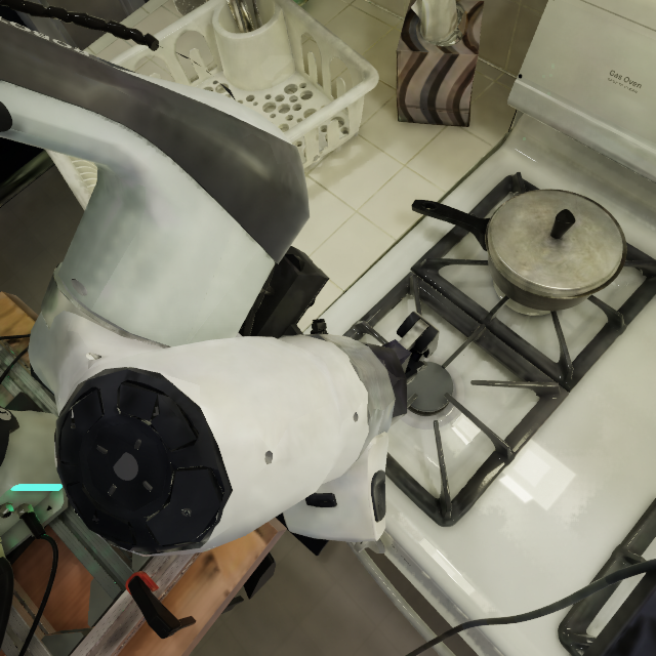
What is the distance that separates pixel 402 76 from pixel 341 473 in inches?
25.35

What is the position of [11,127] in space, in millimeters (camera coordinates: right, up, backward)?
(-110, 70, -171)

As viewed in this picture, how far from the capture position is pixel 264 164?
212 millimetres

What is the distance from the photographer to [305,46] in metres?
0.902

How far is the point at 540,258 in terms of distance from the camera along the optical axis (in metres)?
0.577

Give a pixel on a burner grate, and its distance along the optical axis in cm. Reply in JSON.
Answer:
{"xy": [633, 306], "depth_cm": 64.1}

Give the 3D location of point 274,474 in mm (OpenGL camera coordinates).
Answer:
(-20, -55, -185)

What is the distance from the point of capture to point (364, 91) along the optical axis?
2.266ft

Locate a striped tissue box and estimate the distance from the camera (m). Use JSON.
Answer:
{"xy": [431, 90], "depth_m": 0.730}

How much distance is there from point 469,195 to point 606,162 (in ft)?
0.609

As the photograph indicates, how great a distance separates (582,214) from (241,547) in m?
0.598

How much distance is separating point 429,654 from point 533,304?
3.648 feet

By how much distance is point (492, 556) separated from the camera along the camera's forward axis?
0.553 m

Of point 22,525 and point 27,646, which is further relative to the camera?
point 22,525

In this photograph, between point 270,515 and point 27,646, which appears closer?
point 270,515

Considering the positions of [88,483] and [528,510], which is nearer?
[88,483]

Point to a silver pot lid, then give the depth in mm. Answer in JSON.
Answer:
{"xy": [525, 243], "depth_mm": 590}

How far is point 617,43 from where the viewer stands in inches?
21.23

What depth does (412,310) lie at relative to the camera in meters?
0.711

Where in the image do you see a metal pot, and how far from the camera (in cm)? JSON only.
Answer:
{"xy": [535, 300], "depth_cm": 60.6}

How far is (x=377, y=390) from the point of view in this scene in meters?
0.288
